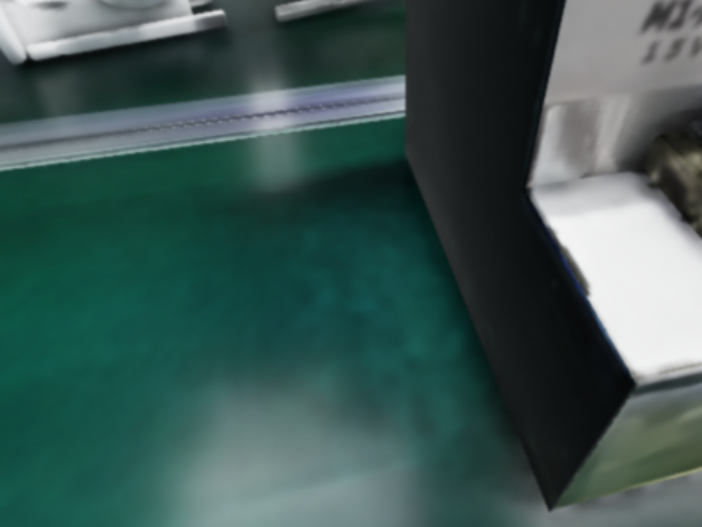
Q1. Are the camera and pixel (511, 471) separated by more than 40 cm? Yes or no?
A1. No.

Q2. Distance from pixel (285, 378) to pixel (137, 214) in cm?
A2. 12.3 cm.

Q3. How far does pixel (96, 77) lie from the point of view of this shot in cm?
A3. 36.8 cm.

Q4. Need depth of pixel (474, 192) from the camera. (Unit: cm)
A4. 17.4 cm.

